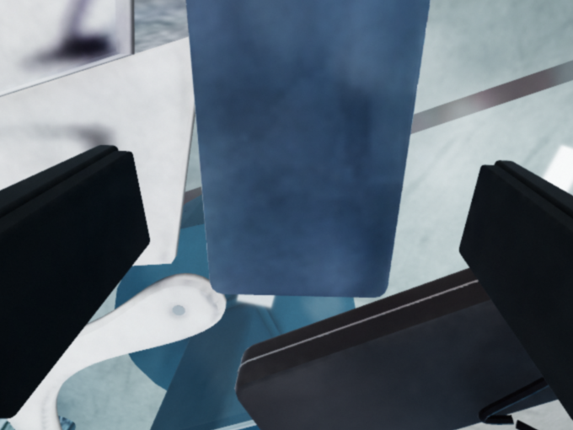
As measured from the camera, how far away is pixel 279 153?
102 mm

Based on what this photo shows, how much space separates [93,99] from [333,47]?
0.251 ft

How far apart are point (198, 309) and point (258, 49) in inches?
4.03

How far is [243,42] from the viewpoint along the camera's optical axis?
90 millimetres

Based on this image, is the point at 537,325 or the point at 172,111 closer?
the point at 537,325

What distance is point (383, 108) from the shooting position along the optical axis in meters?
0.094

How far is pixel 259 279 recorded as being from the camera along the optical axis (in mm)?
121

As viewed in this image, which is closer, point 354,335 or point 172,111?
point 172,111

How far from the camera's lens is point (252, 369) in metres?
0.144

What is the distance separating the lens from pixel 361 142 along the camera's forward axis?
0.098 meters

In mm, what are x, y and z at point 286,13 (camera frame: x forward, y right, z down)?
(86, 0, -52)

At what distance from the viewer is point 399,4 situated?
0.271ft

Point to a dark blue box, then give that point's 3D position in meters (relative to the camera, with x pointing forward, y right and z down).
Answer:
[291, 149], at (0.101, 0.002, -0.020)

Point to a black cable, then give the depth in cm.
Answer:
(500,405), 12.3 cm

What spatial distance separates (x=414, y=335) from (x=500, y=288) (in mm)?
72

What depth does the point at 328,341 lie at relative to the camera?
5.39 inches

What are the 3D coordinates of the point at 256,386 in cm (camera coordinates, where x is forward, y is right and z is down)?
(14.0, -1.1, 6.8)

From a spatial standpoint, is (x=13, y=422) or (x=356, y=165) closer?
(x=356, y=165)

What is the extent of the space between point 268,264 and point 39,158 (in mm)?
84
